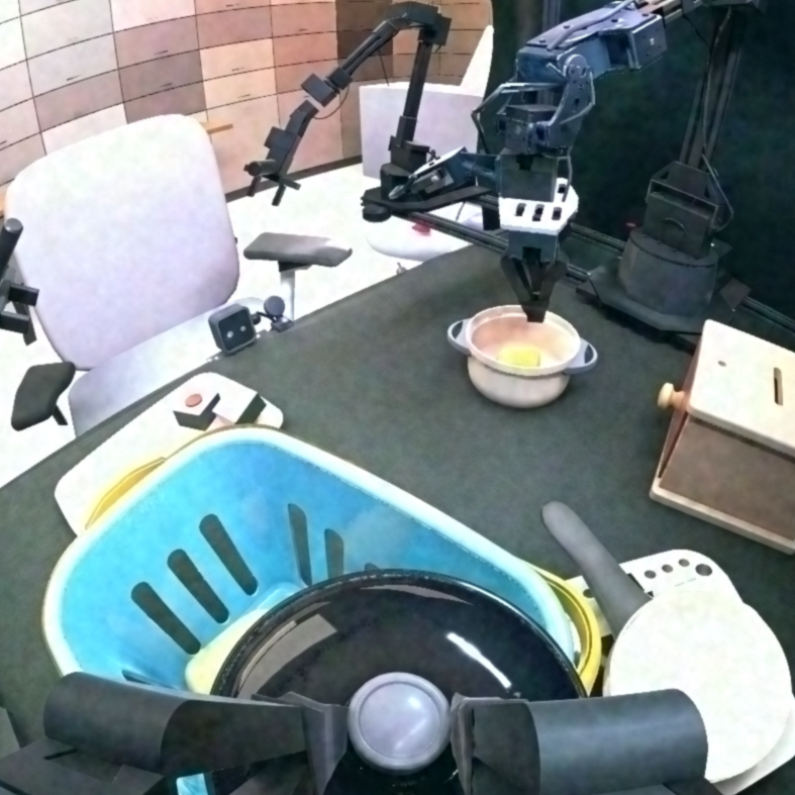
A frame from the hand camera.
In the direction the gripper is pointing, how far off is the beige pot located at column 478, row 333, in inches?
Approx. 14.7 inches
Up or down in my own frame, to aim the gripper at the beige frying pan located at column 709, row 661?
Down
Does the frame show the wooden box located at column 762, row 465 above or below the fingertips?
Above
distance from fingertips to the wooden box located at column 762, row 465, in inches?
Approx. 13.5 inches
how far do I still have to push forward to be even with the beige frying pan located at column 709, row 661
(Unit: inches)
Approx. 6.4 inches
